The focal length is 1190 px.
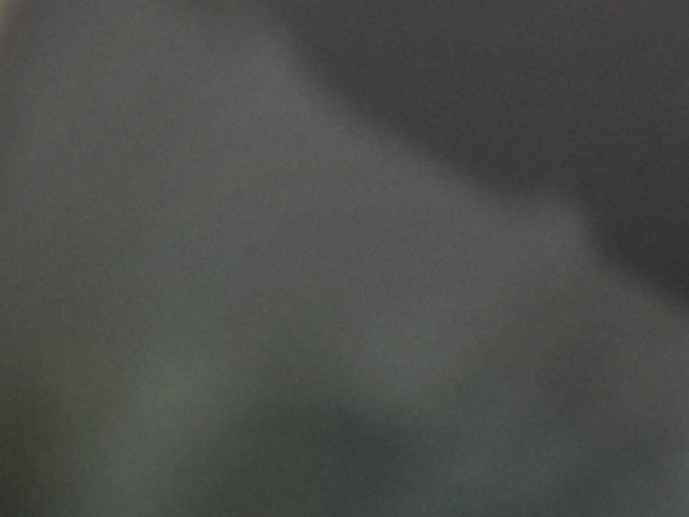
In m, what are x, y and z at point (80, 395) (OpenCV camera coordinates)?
(-0.015, 0.008, 0.066)

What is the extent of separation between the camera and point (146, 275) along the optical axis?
2.52 inches

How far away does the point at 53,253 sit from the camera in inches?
2.60

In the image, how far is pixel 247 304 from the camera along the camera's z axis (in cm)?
6.3

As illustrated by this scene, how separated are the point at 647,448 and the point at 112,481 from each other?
29mm

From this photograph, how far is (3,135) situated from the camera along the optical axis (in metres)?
0.067

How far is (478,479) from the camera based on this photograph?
6.2cm

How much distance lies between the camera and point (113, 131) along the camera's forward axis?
64 millimetres

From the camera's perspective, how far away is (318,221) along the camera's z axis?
61 mm

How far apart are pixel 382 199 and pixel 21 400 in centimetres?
2.4

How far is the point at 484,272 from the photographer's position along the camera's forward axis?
0.060 m

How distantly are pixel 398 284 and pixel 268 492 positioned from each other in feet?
0.045

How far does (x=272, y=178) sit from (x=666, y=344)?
0.071 ft

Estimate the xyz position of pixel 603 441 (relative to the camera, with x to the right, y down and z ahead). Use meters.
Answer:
(0.013, 0.009, 0.061)

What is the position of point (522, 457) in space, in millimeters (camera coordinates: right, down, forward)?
(9, 10, 62)

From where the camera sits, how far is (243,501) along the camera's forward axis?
0.065 meters
